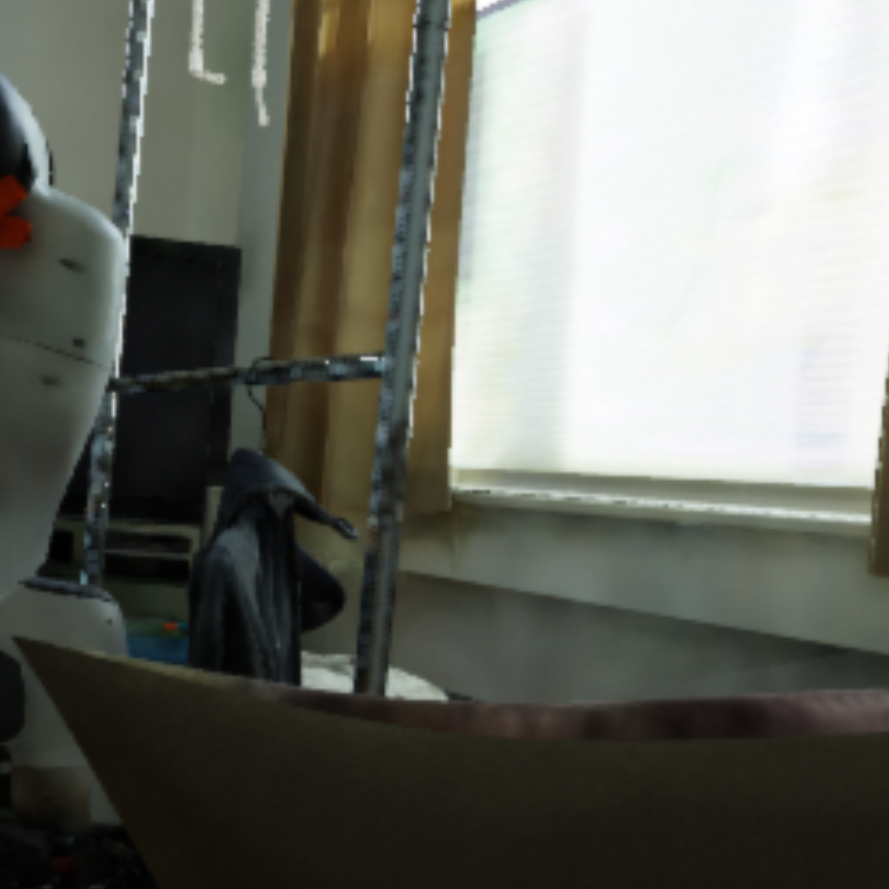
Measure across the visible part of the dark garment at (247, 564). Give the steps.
Actual span ≈ 14.7 cm
Edge pixels: (195, 553), (342, 585)
Span in pixels = √((342 − 195)² + (585 − 553)²) = 150 px
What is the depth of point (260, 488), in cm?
98.2
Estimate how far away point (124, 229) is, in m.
1.435
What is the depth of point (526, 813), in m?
0.322
